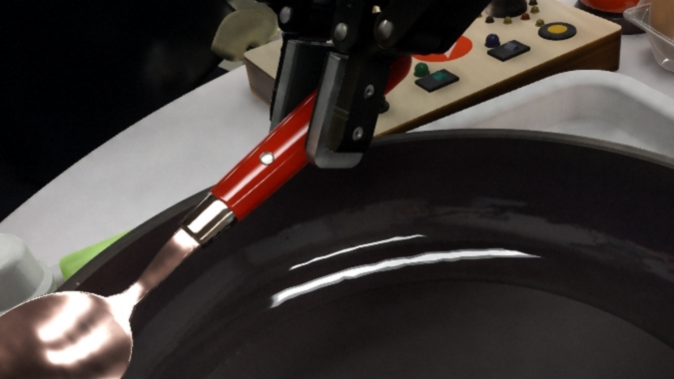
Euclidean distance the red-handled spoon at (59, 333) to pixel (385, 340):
15 centimetres
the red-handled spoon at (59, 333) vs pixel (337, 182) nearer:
The red-handled spoon at (59, 333)
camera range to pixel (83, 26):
105 centimetres
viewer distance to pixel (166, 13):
106 centimetres
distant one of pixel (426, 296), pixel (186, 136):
Pixel (186, 136)
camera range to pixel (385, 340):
36 centimetres
